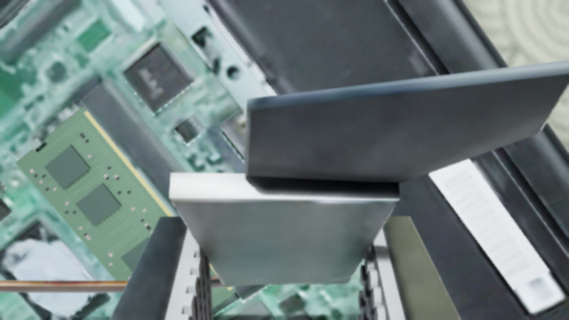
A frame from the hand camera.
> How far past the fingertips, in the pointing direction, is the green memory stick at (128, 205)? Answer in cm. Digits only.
6.9
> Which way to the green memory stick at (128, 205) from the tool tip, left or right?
left
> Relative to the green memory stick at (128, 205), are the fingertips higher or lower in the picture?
lower
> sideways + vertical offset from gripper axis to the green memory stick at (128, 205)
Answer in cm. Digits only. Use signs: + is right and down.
-4.4, 2.6
